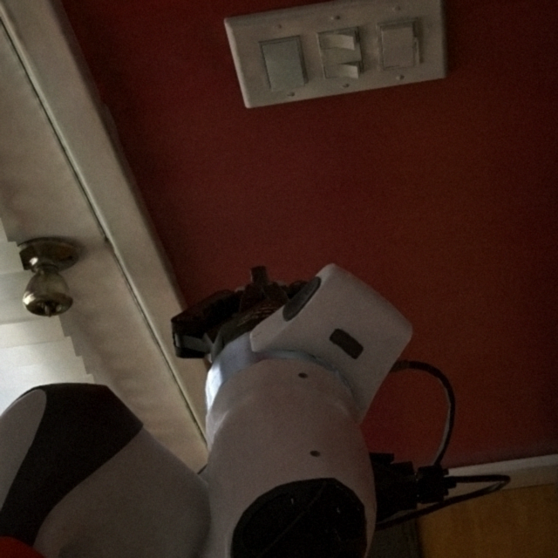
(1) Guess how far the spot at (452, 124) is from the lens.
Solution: Approx. 1.34 meters
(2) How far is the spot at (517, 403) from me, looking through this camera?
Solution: Approx. 1.97 meters
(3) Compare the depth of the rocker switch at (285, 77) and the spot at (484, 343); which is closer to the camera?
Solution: The rocker switch at (285, 77)
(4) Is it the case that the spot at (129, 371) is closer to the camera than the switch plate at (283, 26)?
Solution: Nope
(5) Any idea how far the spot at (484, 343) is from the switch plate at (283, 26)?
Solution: Approx. 0.72 meters
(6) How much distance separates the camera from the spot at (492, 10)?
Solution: Approx. 1.19 meters
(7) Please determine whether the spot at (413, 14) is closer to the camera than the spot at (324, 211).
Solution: Yep
